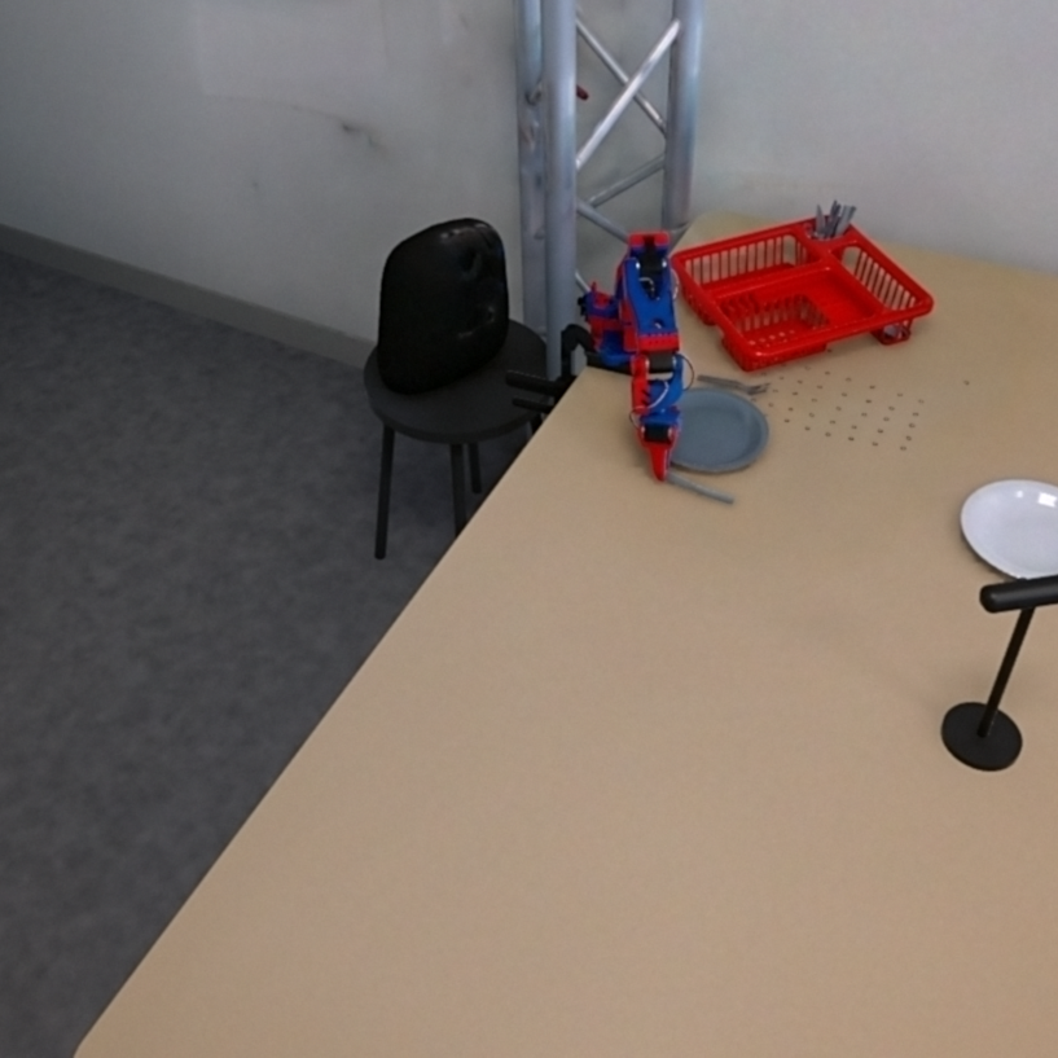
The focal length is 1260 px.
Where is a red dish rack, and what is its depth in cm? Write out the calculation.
Pixel: (819, 286)
Edges: (699, 318), (901, 269)
Size in the image = √((901 - 699)² + (318 - 269)²) = 208 px
True size ≈ 30.0 cm
Distance = focal length × true size / size in the image = 1260 × 30.0 / 208 = 181.7 cm
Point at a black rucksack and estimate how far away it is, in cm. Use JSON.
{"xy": [424, 277], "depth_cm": 199.6}
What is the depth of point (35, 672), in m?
2.417
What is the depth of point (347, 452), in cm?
282.4
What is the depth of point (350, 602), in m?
2.495
